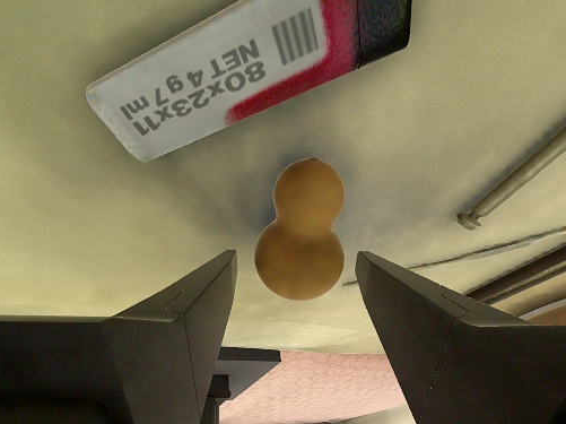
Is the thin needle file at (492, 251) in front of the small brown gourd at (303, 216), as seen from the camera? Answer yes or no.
No
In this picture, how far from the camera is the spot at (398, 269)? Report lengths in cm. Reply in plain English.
Looking through the camera, the spot at (398, 269) is about 8.6 centimeters away.
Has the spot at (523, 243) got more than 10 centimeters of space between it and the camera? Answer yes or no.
Yes
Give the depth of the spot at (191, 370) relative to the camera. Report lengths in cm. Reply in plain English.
Looking through the camera, the spot at (191, 370) is about 5.9 centimeters away.
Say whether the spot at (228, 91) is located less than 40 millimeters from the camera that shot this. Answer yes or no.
No
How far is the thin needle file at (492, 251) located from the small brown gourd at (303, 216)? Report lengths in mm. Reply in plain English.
The estimated distance from the small brown gourd at (303, 216) to the thin needle file at (492, 251) is 135 millimeters.
